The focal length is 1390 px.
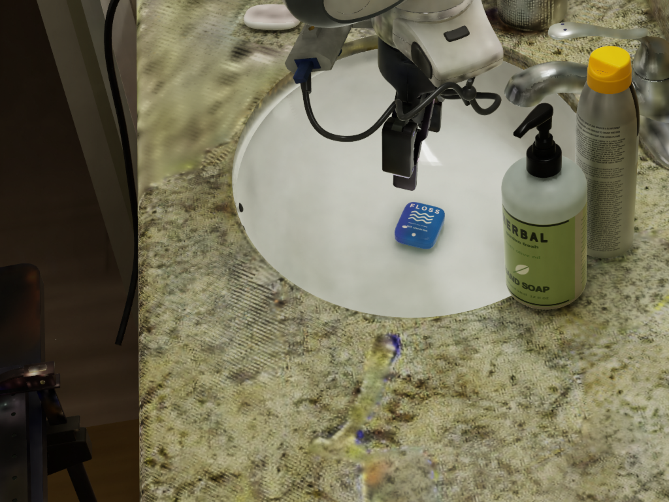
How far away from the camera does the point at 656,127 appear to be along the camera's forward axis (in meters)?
1.30

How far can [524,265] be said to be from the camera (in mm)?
1132

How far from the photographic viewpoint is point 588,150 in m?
1.12

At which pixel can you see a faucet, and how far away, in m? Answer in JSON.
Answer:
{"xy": [561, 74], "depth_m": 1.271}

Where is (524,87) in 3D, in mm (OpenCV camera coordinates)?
(175, -150, 1273)

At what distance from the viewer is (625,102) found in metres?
1.09

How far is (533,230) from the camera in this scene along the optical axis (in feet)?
3.61

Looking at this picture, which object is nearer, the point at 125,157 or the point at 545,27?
the point at 545,27

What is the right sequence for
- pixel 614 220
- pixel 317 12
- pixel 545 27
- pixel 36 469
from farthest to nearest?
pixel 545 27, pixel 36 469, pixel 614 220, pixel 317 12

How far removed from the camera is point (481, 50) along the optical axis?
1.14m

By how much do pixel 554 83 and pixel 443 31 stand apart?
17.2cm

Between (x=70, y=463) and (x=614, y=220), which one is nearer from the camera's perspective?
(x=614, y=220)

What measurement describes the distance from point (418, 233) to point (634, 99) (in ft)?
1.26

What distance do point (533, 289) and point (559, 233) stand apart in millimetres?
66

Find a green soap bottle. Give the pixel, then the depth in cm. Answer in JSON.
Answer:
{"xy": [536, 213], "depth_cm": 108.7}

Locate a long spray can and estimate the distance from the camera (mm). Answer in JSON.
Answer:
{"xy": [607, 229], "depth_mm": 1174}

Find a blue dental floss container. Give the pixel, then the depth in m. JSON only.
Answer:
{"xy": [428, 220], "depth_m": 1.451}

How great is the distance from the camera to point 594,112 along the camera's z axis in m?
1.10

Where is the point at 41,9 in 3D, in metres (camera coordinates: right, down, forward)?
(-0.371, -0.306, 1.758)

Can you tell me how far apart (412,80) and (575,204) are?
0.668ft

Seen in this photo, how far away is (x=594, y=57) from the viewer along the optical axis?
1.09m
